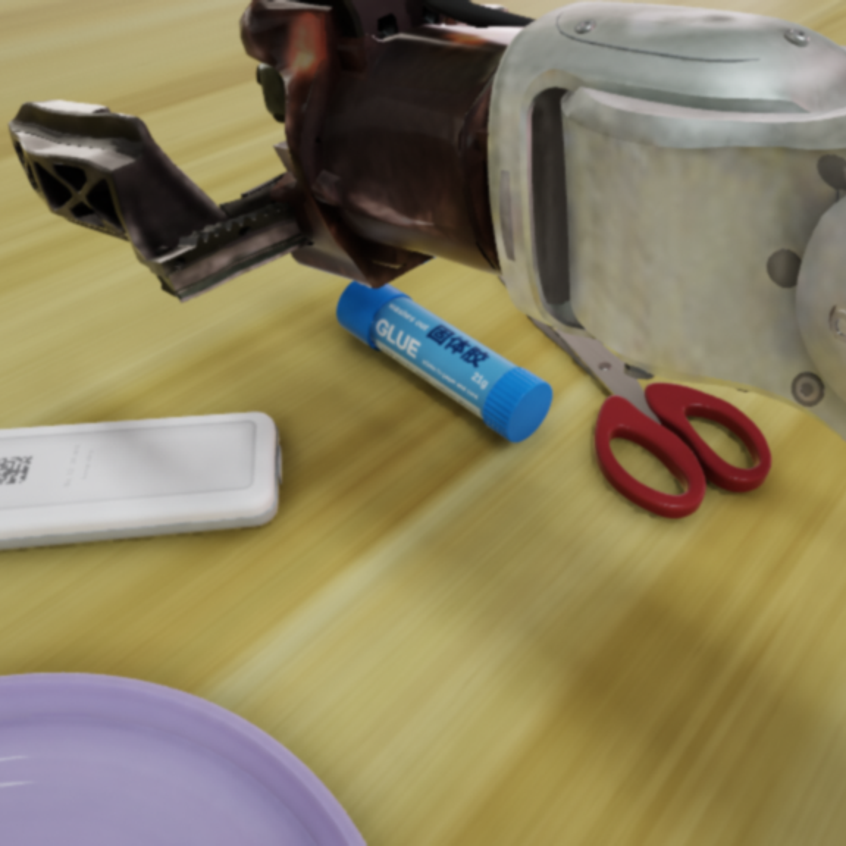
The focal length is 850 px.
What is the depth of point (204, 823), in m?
0.206
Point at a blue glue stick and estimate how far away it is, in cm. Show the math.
Position in the image: (384, 312)
Edges: (427, 380), (460, 330)
Apparent size = √((460 - 427)² + (380 - 330)²) = 60 px
Physical size ≈ 2.3 cm
Distance from the camera = focal length × physical size / apparent size = 850 × 2.3 / 60 = 32.6 cm
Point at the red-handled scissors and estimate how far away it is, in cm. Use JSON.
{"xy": [661, 419], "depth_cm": 33.0}
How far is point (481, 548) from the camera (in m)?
0.284
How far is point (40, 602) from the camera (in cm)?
25.7
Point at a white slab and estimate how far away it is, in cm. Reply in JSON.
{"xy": [8, 492], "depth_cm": 27.1}
